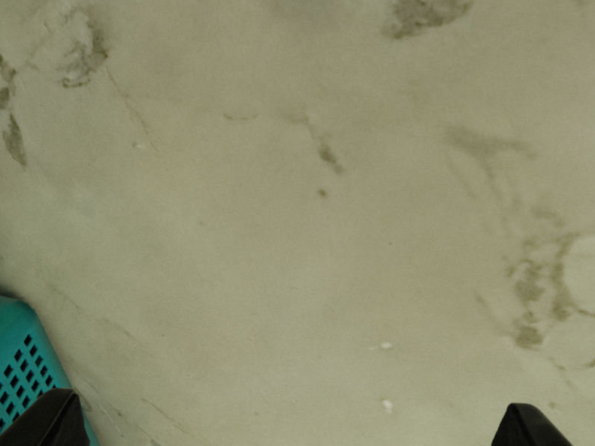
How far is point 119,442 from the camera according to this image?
1.792 ft

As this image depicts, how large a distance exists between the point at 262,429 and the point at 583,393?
0.710 feet

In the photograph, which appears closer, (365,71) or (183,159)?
(365,71)

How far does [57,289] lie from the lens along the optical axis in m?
0.443

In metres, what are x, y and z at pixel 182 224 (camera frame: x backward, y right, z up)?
(-0.359, -0.062, -0.001)

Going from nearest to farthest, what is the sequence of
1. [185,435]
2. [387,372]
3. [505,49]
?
1. [505,49]
2. [387,372]
3. [185,435]

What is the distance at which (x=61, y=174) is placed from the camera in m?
0.371

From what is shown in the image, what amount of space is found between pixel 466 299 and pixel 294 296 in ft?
0.308

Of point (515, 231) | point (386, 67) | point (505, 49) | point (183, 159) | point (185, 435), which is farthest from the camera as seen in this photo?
point (185, 435)

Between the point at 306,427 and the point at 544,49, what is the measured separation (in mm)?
291

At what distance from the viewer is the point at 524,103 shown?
0.248 m

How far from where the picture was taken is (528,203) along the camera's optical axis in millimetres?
274

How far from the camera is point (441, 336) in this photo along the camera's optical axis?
13.34 inches

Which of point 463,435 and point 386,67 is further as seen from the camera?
point 463,435

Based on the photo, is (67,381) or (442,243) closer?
(442,243)

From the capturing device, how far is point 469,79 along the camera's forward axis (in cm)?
25.0

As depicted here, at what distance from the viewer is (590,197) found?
0.860 ft

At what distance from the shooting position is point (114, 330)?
44.8cm

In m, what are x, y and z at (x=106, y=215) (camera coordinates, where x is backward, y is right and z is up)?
(-0.378, -0.110, 0.004)

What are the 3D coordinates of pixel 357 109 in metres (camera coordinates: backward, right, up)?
(-0.276, 0.026, 0.048)

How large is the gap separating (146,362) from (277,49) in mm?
268

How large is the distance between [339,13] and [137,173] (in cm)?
14.9

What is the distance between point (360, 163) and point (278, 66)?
0.184 feet
